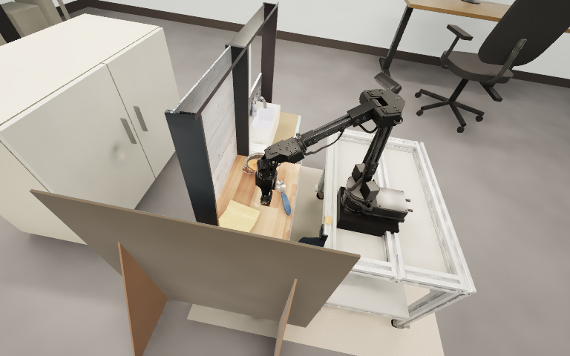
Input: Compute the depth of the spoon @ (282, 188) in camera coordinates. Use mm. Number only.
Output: 845
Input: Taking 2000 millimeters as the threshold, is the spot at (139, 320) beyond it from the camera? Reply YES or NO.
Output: NO
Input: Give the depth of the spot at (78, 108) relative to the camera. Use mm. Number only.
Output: 856
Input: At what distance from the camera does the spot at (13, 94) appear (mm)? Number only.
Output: 750
